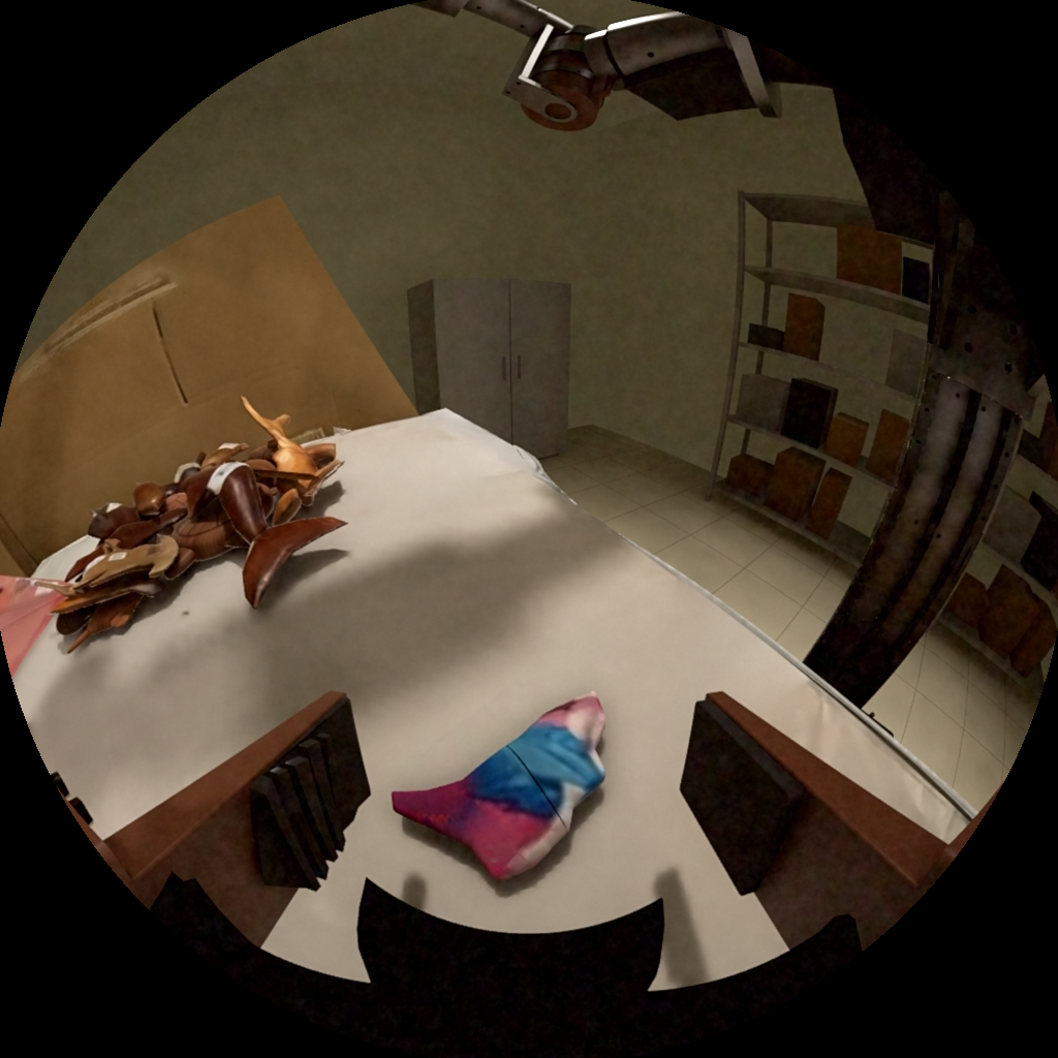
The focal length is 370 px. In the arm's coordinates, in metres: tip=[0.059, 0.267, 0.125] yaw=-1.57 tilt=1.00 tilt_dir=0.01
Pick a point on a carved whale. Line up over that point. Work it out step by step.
Carved whale: pixel (244, 494)
Spot straight below the gripper: (527, 806)
Gap right in the image ≈ -0.203 m
Gap up in the image ≈ 0.159 m
Image right, in the arm's axes = (cos(yaw), sin(yaw)) = (cos(-1.57), sin(-1.57)) = (0.001, -1.000)
Image up, in the arm's axes = (-sin(yaw), cos(yaw)) = (1.000, 0.001)
Move = gap right × image right + gap up × image up = -0.203 × (0.001, -1.000) + 0.159 × (1.000, 0.001) = (0.159, 0.203) m
New position = tip + move = (0.059, 0.267) + (0.159, 0.203) = (0.218, 0.470) m
Length of the move = √(0.159² + 0.203²) = 0.258 m
Already lined up (within 0.02 m)? 0.258 ≥ 0.02, so no
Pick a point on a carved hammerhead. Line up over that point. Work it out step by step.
Carved hammerhead: pixel (119, 558)
Spot straight below the gripper: (527, 806)
Gap right in the image ≈ -0.313 m
Gap up in the image ≈ 0.089 m
Image right, in the arm's axes = (cos(yaw), sin(yaw)) = (cos(-1.57), sin(-1.57)) = (0.001, -1.000)
Image up, in the arm's axes = (-sin(yaw), cos(yaw)) = (1.000, 0.001)
Move = gap right × image right + gap up × image up = -0.313 × (0.001, -1.000) + 0.089 × (1.000, 0.001) = (0.089, 0.313) m
New position = tip + move = (0.059, 0.267) + (0.089, 0.313) = (0.148, 0.580) m
Length of the move = √(0.089² + 0.313²) = 0.325 m
Already lined up (within 0.02 m)? 0.325 ≥ 0.02, so no
